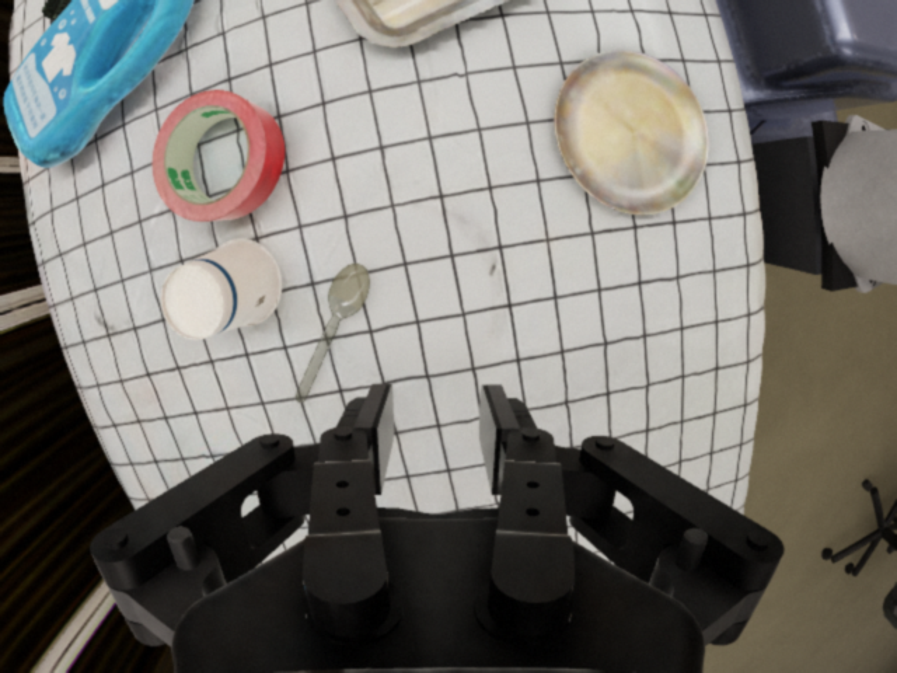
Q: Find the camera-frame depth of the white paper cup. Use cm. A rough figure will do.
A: Around 27 cm.
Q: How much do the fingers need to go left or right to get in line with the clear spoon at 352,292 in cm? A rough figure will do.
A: 7 cm to the left.
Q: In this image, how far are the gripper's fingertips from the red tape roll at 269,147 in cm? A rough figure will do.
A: Around 24 cm.
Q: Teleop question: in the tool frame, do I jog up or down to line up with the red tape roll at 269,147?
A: Up.
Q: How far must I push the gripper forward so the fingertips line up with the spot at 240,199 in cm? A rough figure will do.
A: Around 17 cm.
